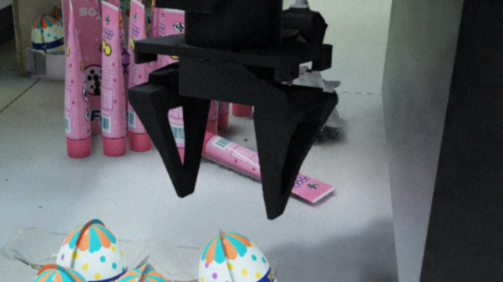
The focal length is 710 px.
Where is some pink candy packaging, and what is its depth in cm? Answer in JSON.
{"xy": [82, 120], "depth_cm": 70.4}
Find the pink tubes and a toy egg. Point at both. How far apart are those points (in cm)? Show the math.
Pink tubes: at (109, 81), depth ≈ 69.2 cm
Toy egg: at (238, 272), depth ≈ 43.9 cm
Offset in the image plane ≈ 17.9 cm
Depth offset = 69.2 - 43.9 = 25.3 cm
Distance = √(offset in the image plane² + depth offset²) = √(17.9² + 25.3²) = 31.0 cm
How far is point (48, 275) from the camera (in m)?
0.409
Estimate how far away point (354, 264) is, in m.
0.551
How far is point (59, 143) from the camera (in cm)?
75.4
